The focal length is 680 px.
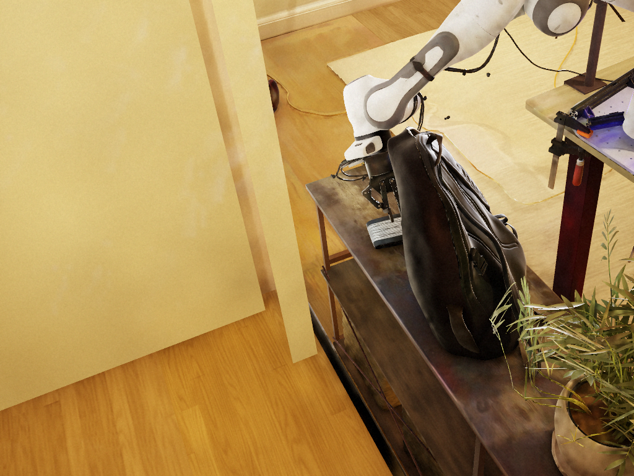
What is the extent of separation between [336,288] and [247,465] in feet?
2.110

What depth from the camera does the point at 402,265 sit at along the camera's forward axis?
5.516 ft

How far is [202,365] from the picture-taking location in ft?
8.216

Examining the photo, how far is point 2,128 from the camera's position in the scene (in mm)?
1846

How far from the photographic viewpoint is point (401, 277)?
5.412 ft

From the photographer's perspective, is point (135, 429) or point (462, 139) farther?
point (462, 139)

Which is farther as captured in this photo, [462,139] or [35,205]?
[462,139]

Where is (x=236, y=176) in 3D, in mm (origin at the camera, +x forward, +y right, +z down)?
(2328, -275, -211)

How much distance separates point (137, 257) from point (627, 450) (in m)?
1.641

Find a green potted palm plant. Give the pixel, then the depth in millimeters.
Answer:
(606, 396), 1052 millimeters

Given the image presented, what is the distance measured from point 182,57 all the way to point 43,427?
138.6 centimetres

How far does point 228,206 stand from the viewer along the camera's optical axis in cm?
229.5

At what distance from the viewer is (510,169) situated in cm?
313.2

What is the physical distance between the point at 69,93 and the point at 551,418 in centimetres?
146.0

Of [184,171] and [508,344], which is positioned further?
[184,171]

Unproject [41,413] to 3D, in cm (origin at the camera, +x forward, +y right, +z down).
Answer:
(242.8, -98.6, 62.5)

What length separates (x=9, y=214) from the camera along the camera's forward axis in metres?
2.003

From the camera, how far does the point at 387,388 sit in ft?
6.842
